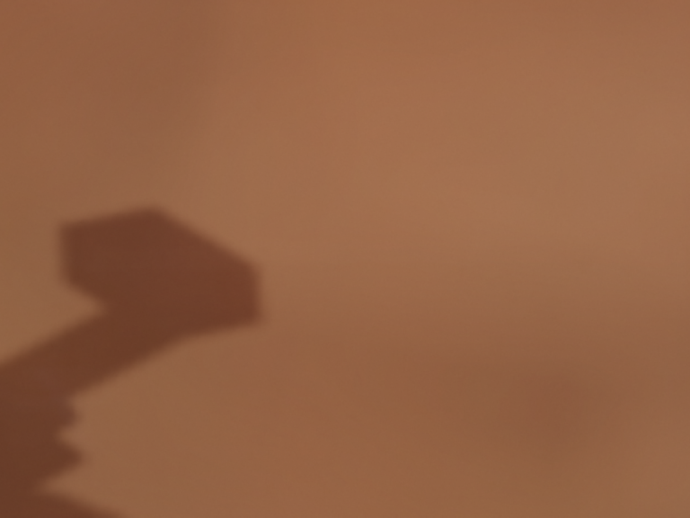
Prompt: Let me know the depth of pixel column 259, row 417.
Response: about 13 inches

Prompt: How far away does pixel column 346, row 459 sit from the point where this was shot?
Response: about 13 inches

Prompt: Are the camera and pixel column 197, row 399 separated by more than 22 inches? Return a boolean.
Response: false

Prompt: Give me the depth of pixel column 54, row 84.
Response: about 14 inches

